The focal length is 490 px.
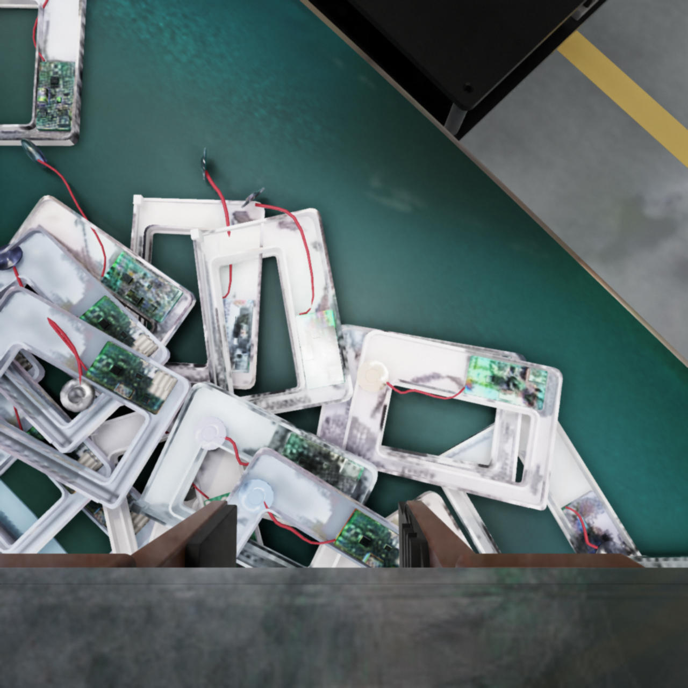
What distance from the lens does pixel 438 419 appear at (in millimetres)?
246

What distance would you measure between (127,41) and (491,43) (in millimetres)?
464

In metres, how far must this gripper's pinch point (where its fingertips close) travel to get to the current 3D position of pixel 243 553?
0.10

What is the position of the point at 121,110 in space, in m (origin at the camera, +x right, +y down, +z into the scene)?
(-0.117, -0.123, 0.260)

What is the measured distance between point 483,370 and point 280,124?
16.4 cm

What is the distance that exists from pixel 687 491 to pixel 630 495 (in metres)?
0.03

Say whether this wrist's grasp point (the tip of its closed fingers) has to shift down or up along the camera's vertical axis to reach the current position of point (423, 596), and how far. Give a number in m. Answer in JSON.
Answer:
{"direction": "up", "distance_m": 0.029}

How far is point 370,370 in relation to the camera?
0.765 ft

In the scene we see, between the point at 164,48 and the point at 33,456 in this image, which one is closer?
the point at 33,456

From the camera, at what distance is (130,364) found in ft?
0.74

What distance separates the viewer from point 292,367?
0.25 metres

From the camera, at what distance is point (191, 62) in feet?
0.86

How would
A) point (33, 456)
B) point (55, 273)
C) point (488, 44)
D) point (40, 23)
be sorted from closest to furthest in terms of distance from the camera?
point (33, 456), point (55, 273), point (40, 23), point (488, 44)

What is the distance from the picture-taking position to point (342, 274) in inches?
9.94

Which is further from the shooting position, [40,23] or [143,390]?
[40,23]

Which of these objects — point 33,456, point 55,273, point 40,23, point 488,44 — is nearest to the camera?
point 33,456

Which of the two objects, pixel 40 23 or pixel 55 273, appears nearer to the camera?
pixel 55 273

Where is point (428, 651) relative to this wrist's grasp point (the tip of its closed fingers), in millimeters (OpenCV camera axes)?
(15, -30, -92)

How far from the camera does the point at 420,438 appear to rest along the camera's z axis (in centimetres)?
24.5

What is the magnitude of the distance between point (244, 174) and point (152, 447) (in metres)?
0.14

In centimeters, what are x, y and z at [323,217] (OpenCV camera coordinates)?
(-1.1, -6.6, 25.5)

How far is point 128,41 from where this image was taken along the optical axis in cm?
26.3

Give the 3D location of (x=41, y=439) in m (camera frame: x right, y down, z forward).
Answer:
(-0.140, 0.044, 0.228)

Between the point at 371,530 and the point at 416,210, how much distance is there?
15.8cm

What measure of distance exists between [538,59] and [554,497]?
648mm

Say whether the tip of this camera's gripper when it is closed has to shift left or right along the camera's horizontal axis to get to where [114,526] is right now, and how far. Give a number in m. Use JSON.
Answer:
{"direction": "left", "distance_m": 0.099}

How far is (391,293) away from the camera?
0.25 meters
